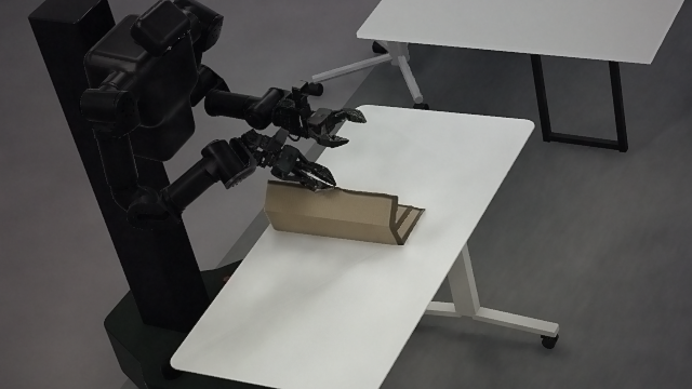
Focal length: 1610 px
> Please identify which of pixel <476, 244> and pixel <364, 345> is nearest the camera.
Pixel <364, 345>.
> Please identify which of pixel <462, 361> and the brown towel near <329, 212> is nearest the camera.
The brown towel near <329, 212>.
> Please identify which of pixel <244, 134> and pixel <98, 320> is nearest the camera.
Pixel <244, 134>.
